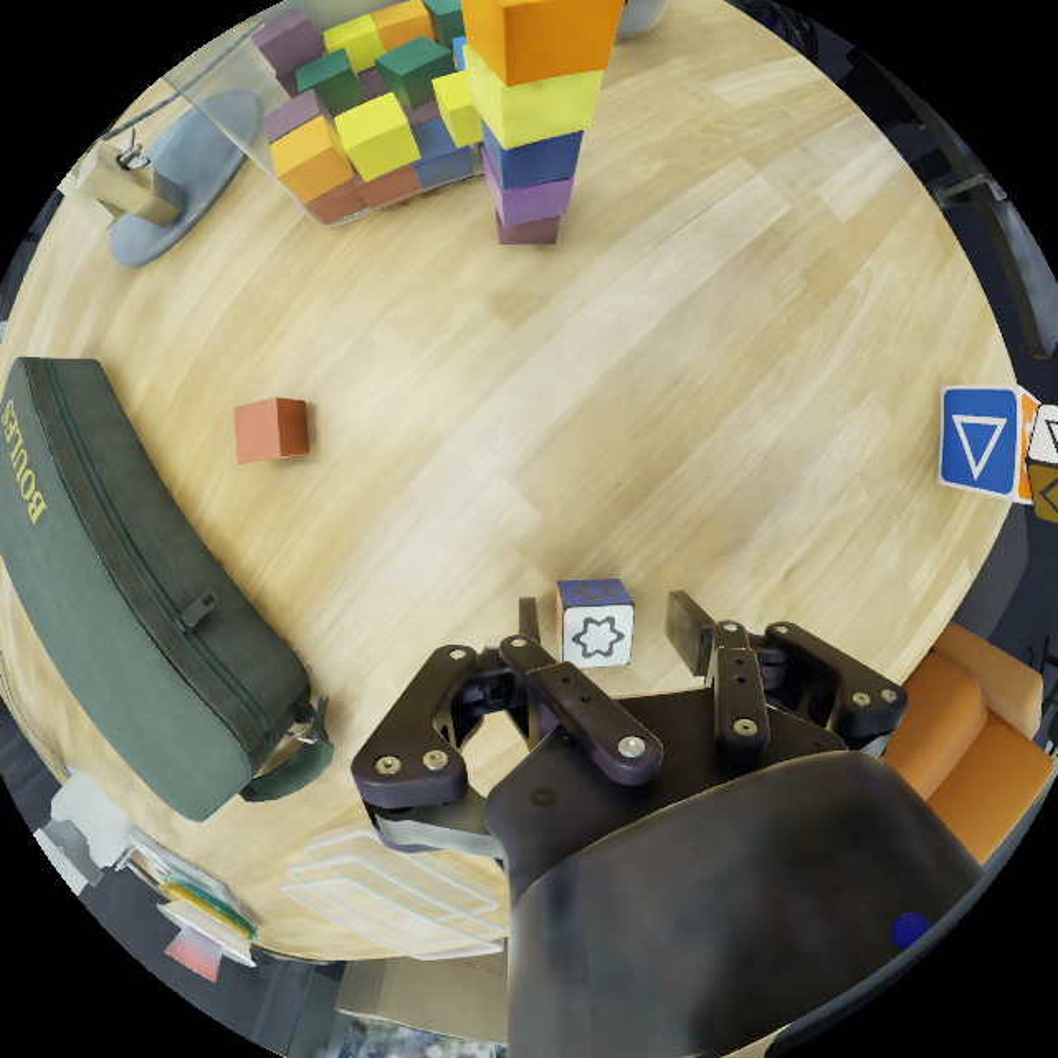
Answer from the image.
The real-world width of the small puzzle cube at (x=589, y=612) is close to 3.1 centimeters.
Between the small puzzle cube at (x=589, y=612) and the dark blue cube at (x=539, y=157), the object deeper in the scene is the small puzzle cube.
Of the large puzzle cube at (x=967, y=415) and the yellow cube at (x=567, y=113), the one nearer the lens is the yellow cube.
